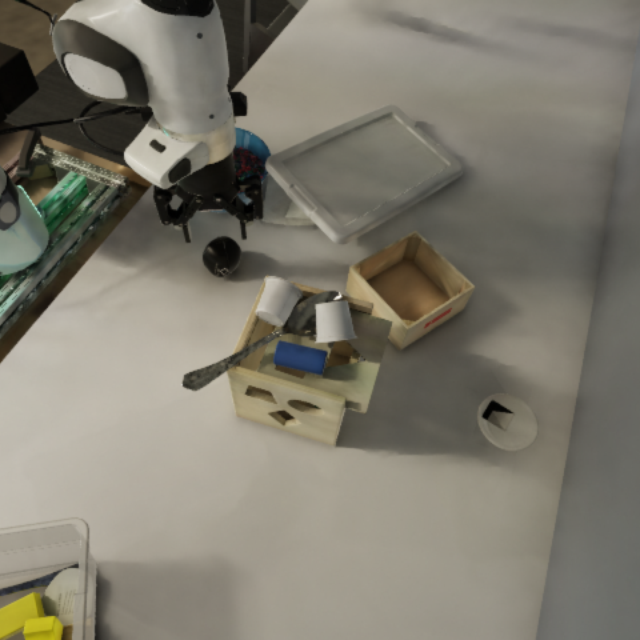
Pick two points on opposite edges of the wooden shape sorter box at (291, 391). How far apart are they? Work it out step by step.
Real span ≈ 14.0 cm
Endpoints: (226, 371), (345, 408)
Span in the image = √((345 − 226)² + (408 − 371)²) = 125 px
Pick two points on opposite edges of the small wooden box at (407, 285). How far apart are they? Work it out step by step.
Real span ≈ 14.5 cm
Endpoints: (377, 252), (441, 323)
Span in the image = √((441 − 377)² + (323 − 252)²) = 96 px
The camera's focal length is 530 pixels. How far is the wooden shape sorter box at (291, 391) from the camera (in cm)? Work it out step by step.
Depth = focal length × real span ÷ span in the image = 530 × 14.0 ÷ 125 = 59.4 cm
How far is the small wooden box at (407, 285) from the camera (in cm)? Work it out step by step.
Depth = focal length × real span ÷ span in the image = 530 × 14.5 ÷ 96 = 80.1 cm
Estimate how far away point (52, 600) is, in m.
0.583
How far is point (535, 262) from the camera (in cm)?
87.5
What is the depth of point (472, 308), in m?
0.821
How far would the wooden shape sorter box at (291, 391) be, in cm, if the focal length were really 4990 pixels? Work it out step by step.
Depth = focal length × real span ÷ span in the image = 4990 × 14.0 ÷ 125 = 558.9 cm
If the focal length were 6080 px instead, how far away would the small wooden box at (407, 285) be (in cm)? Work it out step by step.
Depth = focal length × real span ÷ span in the image = 6080 × 14.5 ÷ 96 = 918.3 cm
